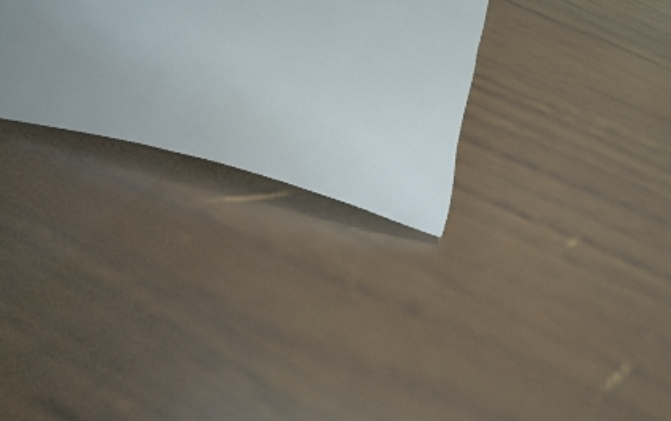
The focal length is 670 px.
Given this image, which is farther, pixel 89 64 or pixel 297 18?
pixel 297 18

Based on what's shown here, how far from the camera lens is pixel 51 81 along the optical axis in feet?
0.43

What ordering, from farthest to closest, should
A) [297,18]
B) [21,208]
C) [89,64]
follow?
[297,18] > [89,64] > [21,208]

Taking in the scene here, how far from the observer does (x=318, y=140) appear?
0.414 feet

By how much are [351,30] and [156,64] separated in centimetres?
4.5

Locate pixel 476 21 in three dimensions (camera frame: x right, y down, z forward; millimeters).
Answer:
(36, -47, 165)

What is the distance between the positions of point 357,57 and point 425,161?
0.03m

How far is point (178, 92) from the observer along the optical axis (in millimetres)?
130

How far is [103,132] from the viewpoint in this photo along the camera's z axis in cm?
12.0

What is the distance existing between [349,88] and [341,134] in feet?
0.05

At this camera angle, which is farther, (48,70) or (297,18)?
(297,18)

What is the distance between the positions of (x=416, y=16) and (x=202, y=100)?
6.2 centimetres

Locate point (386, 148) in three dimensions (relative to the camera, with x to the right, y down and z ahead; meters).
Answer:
(0.010, -0.012, 0.128)

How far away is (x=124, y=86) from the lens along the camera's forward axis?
131 millimetres

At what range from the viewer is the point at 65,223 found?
0.11m

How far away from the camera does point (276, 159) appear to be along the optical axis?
0.395 ft

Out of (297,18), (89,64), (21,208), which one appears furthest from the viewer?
(297,18)

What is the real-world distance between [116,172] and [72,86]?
21mm

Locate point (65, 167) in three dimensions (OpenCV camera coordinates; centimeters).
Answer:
(-4.7, -0.8, 12.2)

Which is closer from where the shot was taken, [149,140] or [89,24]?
[149,140]

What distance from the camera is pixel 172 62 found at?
13.8cm

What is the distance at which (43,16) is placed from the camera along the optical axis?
14.5 centimetres

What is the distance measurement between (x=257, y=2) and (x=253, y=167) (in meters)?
0.06
